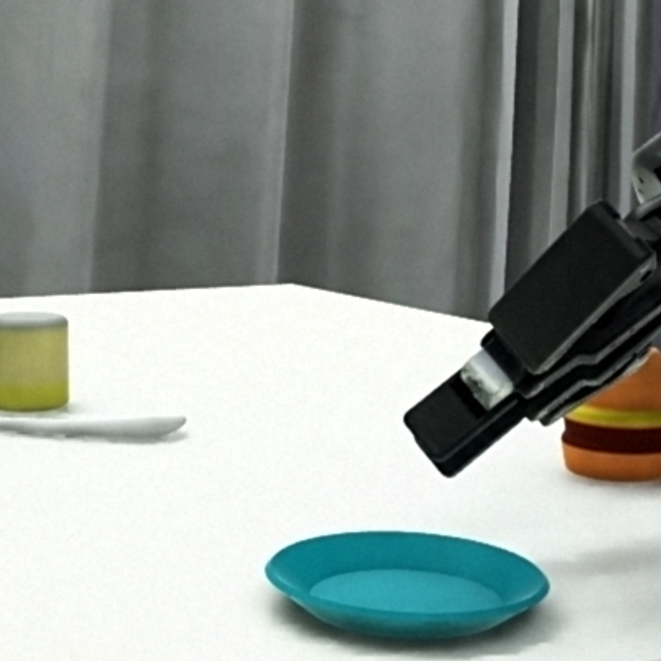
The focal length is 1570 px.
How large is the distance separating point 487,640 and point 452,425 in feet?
0.276

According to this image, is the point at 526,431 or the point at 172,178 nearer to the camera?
the point at 526,431

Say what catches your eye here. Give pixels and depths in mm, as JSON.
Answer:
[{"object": "blue dish", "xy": [392, 572], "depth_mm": 574}, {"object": "spoon", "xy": [162, 423], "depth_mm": 797}, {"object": "green can", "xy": [36, 381], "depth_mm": 856}]

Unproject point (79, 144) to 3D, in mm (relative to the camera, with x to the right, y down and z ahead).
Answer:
(-333, -246, 2068)

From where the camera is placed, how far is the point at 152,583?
1.844 feet

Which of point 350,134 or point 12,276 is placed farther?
point 350,134

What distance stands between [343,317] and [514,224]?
1294mm

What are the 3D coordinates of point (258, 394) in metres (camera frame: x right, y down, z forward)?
(-0.043, 0.038, 0.934)

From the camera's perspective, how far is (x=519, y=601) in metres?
0.513

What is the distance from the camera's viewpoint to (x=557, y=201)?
247.7 centimetres

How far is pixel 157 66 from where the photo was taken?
7.270ft

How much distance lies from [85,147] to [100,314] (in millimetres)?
851

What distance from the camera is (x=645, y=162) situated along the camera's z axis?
1.888 ft

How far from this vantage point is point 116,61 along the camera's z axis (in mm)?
2188

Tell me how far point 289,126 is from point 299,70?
0.086 meters

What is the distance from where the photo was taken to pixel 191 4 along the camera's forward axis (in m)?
2.215

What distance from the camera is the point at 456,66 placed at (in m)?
2.401

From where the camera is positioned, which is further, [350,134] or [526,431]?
[350,134]
